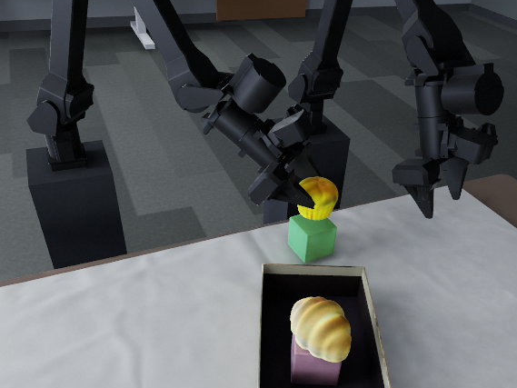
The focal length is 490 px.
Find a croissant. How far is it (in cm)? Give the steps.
Location: (326, 333)
Opposite edges: (290, 329), (350, 329)
Apparent size = 350 - 290 = 60 px
Real size ~ 7.7 cm
Distance from the camera = focal length * real size / apparent size = 490 * 7.7 / 60 = 62.9 cm
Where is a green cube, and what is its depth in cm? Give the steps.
Location: (316, 246)
Opposite edges: (288, 236), (334, 242)
Apparent size = sqrt((334 - 288)**2 + (242 - 236)**2) = 46 px
Real size ~ 8.2 cm
Distance from the camera = focal length * real size / apparent size = 490 * 8.2 / 46 = 87.3 cm
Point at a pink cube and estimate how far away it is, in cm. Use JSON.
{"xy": [312, 365], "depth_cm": 62.4}
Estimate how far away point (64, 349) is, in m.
0.670
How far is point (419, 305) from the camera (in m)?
0.783
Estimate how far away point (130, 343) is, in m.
0.686
